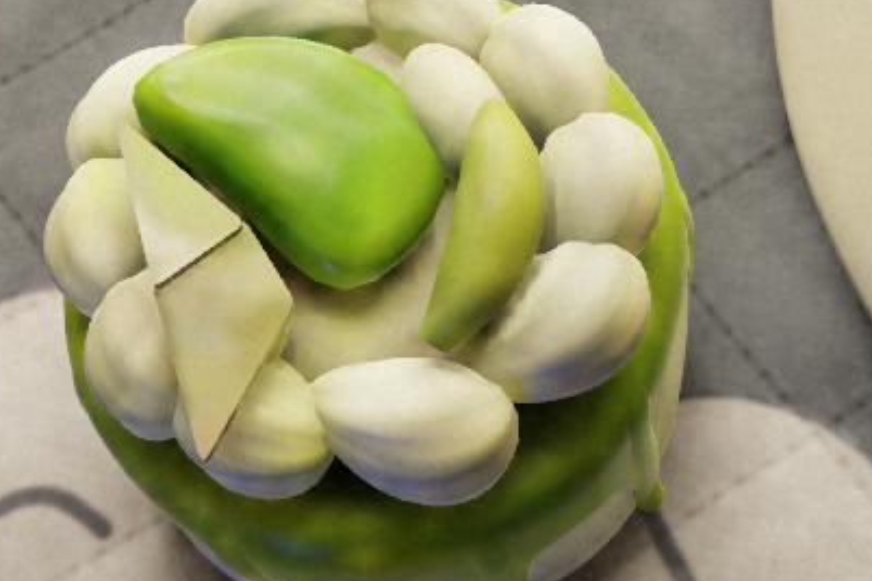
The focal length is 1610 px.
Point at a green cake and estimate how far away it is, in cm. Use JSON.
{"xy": [341, 412], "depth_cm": 14.1}
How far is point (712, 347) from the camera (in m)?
0.19
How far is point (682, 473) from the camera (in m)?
0.18
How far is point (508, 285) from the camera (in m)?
0.14
